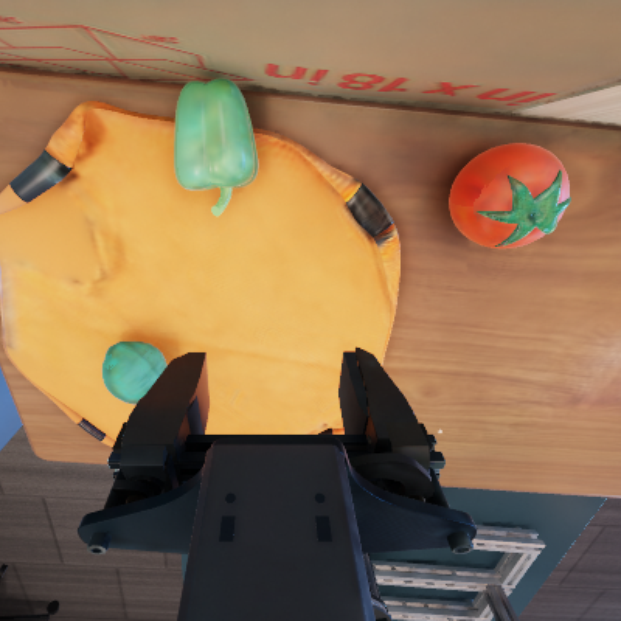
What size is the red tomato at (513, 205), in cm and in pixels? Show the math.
Physical span ~ 6.0 cm
Endpoints: (486, 150), (532, 242)
Span in the image = sqrt((532 - 486)**2 + (242 - 150)**2) = 103 px
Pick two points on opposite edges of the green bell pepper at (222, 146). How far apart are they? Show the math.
Physical span ~ 4.6 cm
Endpoints: (174, 152), (255, 143)
Span in the image = sqrt((255 - 174)**2 + (152 - 143)**2) = 81 px
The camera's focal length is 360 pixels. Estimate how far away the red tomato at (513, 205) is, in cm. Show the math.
Distance = focal length * physical span / span in the image = 360 * 6.0 / 103 = 21.0 cm
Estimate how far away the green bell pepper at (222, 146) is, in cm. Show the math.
Distance = focal length * physical span / span in the image = 360 * 4.6 / 81 = 20.4 cm
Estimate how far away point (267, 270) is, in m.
0.264
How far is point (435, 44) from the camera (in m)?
0.133
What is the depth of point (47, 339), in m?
0.289
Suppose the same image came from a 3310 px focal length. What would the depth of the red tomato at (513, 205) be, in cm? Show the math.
Distance = focal length * physical span / span in the image = 3310 * 6.0 / 103 = 192.8 cm
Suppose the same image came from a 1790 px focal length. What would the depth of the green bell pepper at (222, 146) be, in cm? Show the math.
Distance = focal length * physical span / span in the image = 1790 * 4.6 / 81 = 101.7 cm
